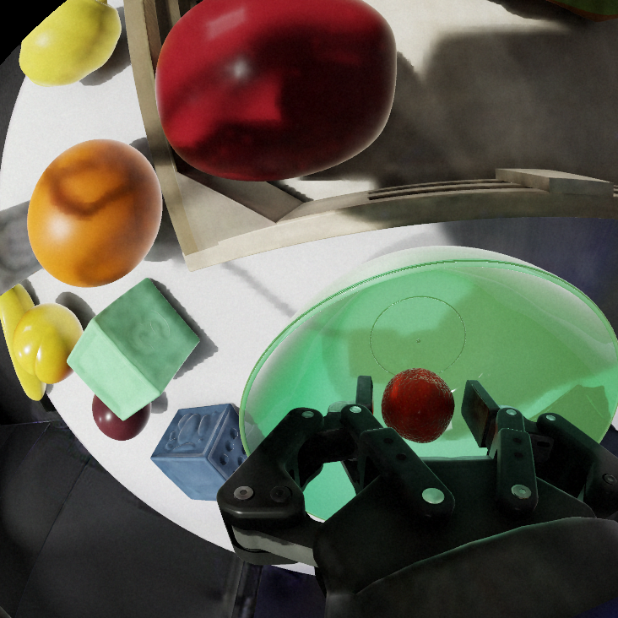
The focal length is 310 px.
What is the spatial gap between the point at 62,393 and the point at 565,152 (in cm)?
46.2

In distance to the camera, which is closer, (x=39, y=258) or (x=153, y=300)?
(x=39, y=258)

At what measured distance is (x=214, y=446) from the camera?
186 millimetres

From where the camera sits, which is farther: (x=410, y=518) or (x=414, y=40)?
(x=414, y=40)

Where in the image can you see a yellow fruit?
[56, 335]

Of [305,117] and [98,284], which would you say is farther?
[98,284]

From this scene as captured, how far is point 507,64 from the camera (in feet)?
0.299

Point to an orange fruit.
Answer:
(71, 222)

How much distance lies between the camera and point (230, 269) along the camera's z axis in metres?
0.169

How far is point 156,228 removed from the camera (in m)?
0.134

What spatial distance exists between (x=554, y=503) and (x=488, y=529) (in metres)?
0.025

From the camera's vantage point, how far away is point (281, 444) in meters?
0.094

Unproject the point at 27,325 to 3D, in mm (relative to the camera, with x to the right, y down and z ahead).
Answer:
(-198, 2, 156)

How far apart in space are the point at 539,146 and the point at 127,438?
31.5 cm

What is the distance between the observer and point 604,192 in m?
0.068

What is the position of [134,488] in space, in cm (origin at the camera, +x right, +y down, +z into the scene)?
(-26.0, 24.1, 34.5)

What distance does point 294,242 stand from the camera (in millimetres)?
101

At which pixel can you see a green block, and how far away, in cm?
(132, 355), 14.7 cm

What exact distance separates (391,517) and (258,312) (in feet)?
0.442

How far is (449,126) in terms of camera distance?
11.3cm
